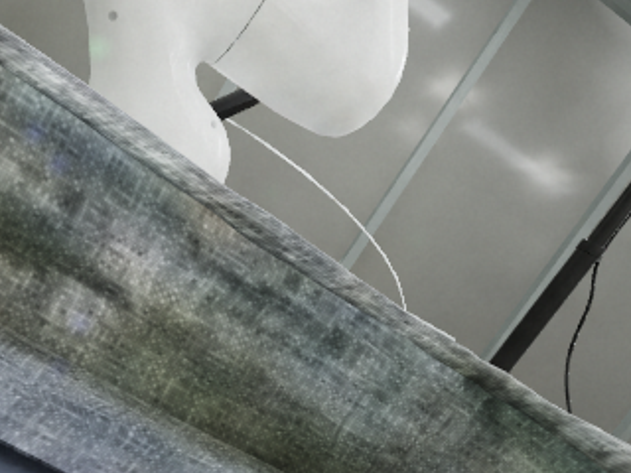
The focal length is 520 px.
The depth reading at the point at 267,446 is 16.3 centimeters.
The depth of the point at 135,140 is 13.4 centimeters.
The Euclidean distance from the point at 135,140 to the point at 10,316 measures 6.5 centimeters.
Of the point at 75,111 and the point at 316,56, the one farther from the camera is the point at 316,56.
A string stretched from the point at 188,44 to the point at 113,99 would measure 6.0 centimeters.
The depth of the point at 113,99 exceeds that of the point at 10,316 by 18.7 centimeters.
